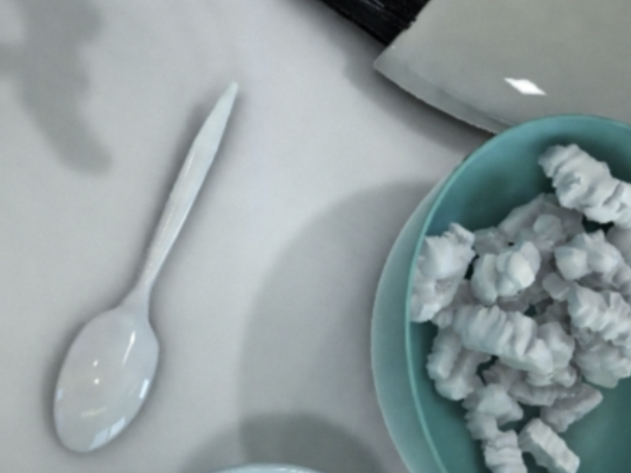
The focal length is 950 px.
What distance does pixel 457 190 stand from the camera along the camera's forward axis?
1.257 feet

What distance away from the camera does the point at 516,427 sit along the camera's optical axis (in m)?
0.399

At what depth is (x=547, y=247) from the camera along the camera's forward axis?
0.386 meters

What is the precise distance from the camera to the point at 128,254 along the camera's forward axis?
34.8 cm

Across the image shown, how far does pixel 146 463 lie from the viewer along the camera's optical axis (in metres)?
0.336

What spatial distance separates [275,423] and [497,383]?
90 millimetres

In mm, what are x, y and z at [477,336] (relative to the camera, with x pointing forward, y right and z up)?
(369, 62, -38)

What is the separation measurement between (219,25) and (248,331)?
123 millimetres

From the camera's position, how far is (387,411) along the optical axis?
335mm

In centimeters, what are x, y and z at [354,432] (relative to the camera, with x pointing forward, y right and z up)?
(37.2, 1.5, -7.6)

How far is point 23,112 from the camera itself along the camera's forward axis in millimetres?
342

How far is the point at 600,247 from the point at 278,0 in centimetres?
16.3

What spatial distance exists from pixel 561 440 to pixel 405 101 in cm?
15.4

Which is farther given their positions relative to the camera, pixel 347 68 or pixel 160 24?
pixel 347 68

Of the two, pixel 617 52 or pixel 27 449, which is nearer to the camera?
pixel 27 449

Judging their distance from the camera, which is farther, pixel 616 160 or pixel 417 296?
pixel 616 160

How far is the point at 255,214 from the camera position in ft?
1.221
